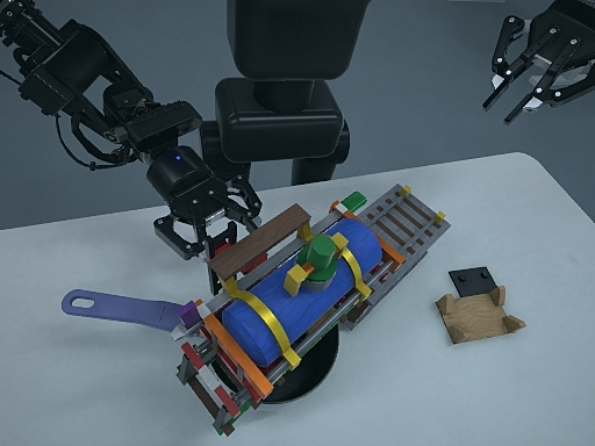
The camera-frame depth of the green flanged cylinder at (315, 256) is 31.1 cm.
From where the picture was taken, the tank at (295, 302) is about 33.1 cm away.
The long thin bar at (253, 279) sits 36.8 cm from the camera.
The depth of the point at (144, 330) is 52.4 cm.
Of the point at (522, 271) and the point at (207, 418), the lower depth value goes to the point at (207, 418).
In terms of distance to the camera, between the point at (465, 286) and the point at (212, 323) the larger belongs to the point at (465, 286).
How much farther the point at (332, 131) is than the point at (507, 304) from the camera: 14.1 cm.
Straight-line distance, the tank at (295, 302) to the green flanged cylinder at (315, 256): 5.2 cm.
